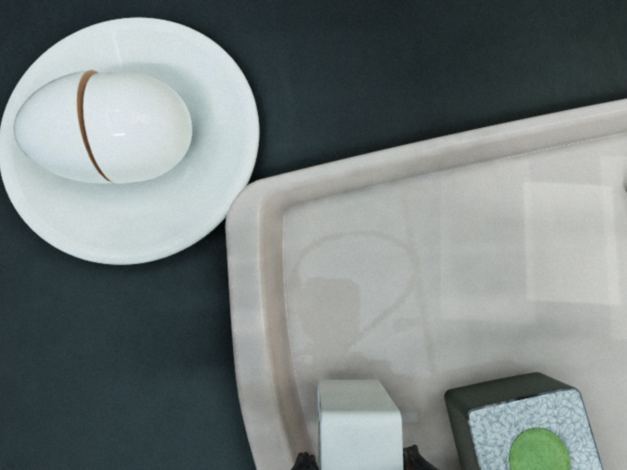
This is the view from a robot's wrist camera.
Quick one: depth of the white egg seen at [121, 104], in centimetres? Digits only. 12.2
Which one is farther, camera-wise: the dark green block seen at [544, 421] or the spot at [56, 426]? spot at [56, 426]
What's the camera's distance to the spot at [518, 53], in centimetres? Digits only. 16.8
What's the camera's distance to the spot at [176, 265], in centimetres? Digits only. 15.8
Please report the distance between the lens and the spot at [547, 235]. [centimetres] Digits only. 15.8
